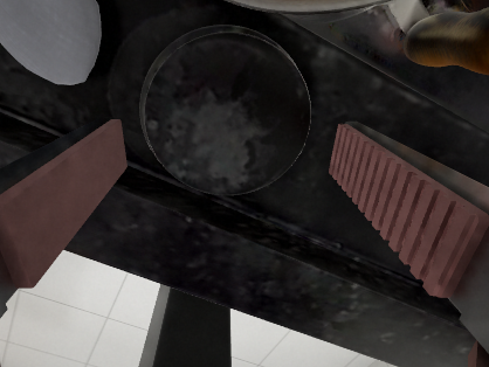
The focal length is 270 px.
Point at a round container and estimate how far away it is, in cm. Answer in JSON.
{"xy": [197, 131], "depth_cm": 11.1}
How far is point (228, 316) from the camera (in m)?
0.543
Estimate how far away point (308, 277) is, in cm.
14.0
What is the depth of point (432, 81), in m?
0.258
